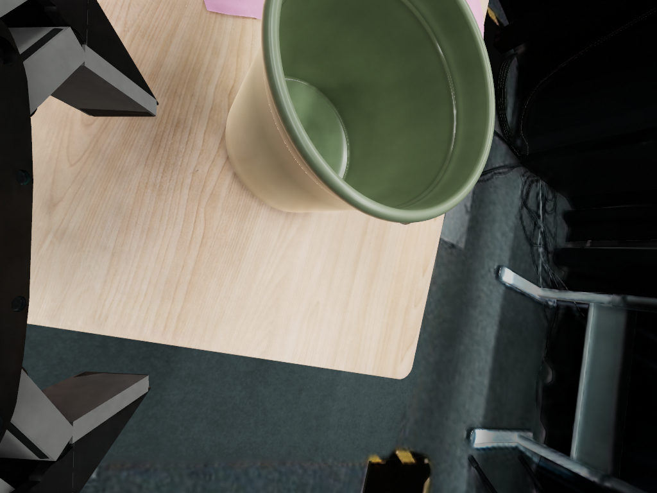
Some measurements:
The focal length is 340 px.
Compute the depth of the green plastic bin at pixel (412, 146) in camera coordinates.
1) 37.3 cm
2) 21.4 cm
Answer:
1
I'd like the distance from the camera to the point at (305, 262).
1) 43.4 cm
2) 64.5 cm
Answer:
1
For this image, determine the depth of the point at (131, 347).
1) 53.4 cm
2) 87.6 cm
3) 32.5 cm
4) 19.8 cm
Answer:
2
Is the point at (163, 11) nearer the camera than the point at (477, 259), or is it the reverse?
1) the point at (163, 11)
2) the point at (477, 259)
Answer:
1
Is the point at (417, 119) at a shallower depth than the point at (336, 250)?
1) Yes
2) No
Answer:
1
